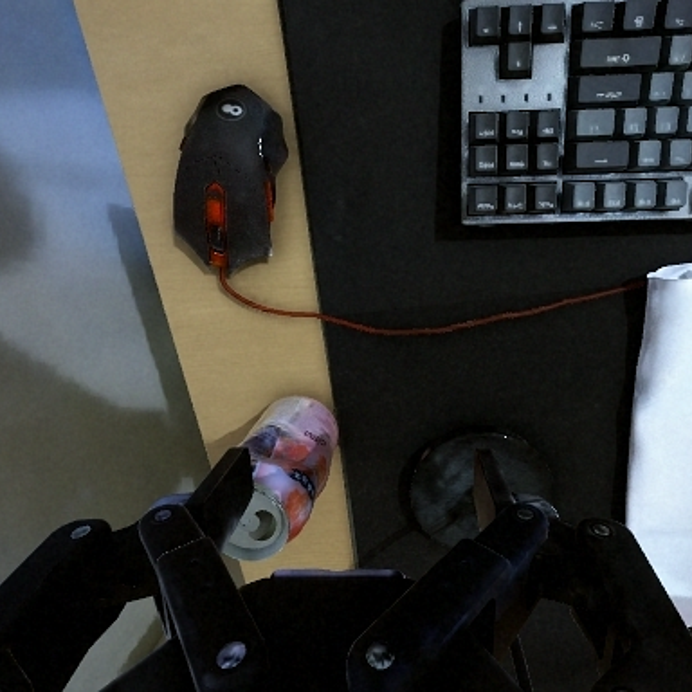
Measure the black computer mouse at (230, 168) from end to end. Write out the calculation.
Physical size ≈ 12.2 cm
Opposite edges: (214, 266), (244, 85)
Apparent size = sqrt((244 - 214)^2 + (266 - 85)^2) = 183 px
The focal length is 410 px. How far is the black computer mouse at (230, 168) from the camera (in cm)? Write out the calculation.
Distance from the camera = focal length * physical size / apparent size = 410 * 12.2 / 183 = 27.3 cm
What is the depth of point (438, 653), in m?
0.075
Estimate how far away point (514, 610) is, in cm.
10.2
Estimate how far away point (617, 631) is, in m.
0.088
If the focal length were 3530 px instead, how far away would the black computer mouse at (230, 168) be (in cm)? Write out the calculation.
Distance from the camera = focal length * physical size / apparent size = 3530 * 12.2 / 183 = 235.3 cm
